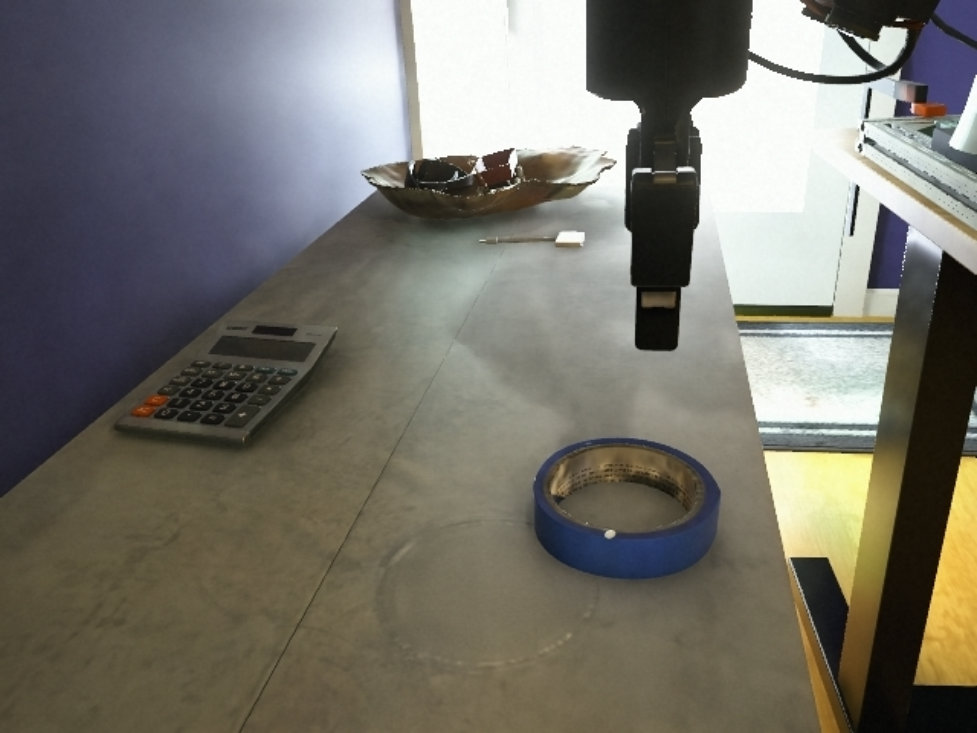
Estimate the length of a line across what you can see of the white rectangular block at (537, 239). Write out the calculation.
Real span ≈ 10.5 cm
Edges: (485, 239), (584, 239)
Apparent span = 584 - 485 = 99 px
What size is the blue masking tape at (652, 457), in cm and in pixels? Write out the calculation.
Real span ≈ 9.0 cm
Edges: (534, 508), (719, 508)
Apparent span = 719 - 534 = 185 px
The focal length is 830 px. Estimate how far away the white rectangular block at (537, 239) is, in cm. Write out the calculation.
Distance from the camera = focal length × real span / apparent span = 830 × 10.5 / 99 = 88.0 cm
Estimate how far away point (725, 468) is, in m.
0.481
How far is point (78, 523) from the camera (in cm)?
46.2
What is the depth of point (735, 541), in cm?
42.1
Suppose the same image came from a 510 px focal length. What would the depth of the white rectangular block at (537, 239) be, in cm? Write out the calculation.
Distance from the camera = focal length × real span / apparent span = 510 × 10.5 / 99 = 54.1 cm
